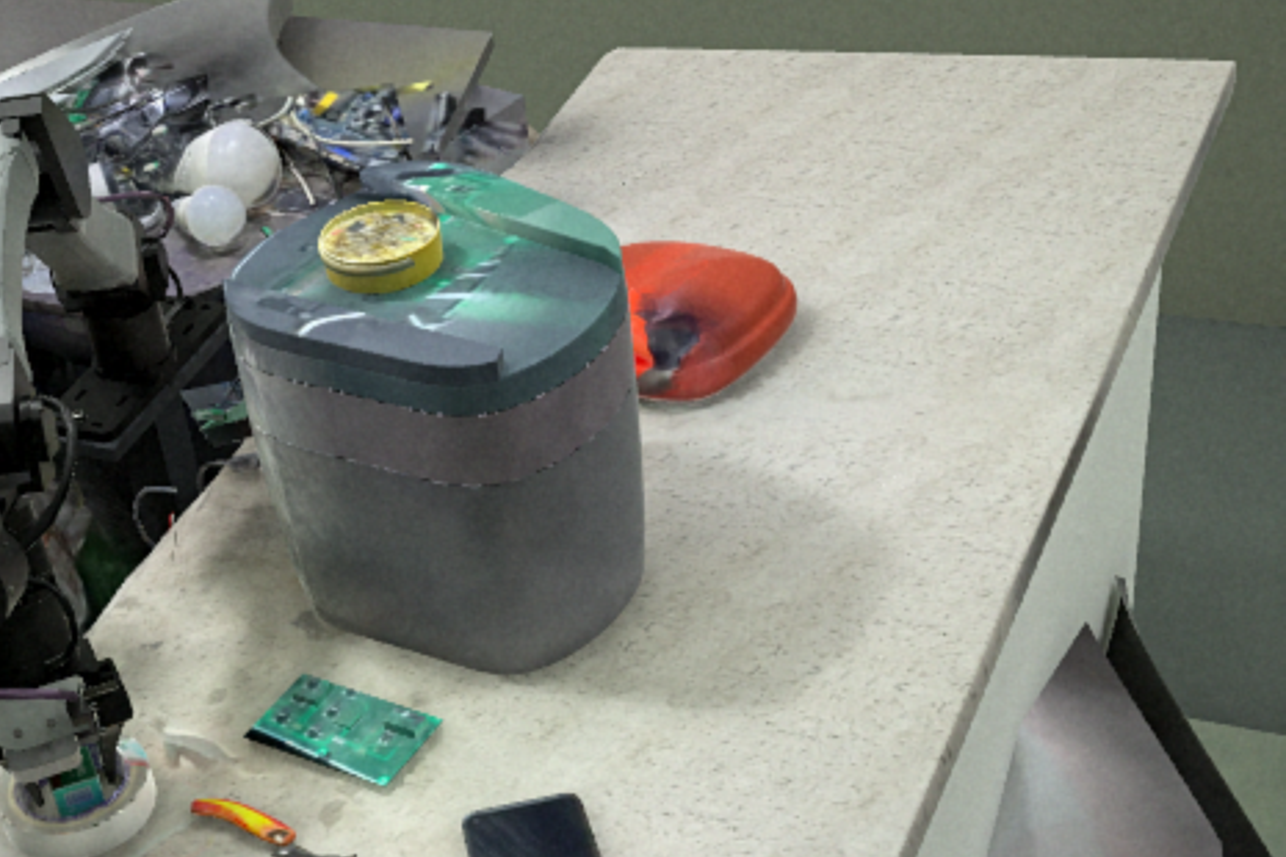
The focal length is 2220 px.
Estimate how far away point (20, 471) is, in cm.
132.2
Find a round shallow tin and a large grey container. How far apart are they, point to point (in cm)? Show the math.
Round shallow tin: pixel (396, 233), depth ≈ 145.6 cm
Large grey container: pixel (524, 468), depth ≈ 139.1 cm
Gap across the image ≈ 17.8 cm
Depth gap = 145.6 - 139.1 = 6.5 cm
Total distance = sqrt(gap across the image^2 + depth gap^2) = sqrt(17.8^2 + 6.5^2) = 18.9 cm
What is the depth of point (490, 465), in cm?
138.4
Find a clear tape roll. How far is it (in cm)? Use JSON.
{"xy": [117, 811], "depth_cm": 141.8}
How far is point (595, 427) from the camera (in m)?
1.417
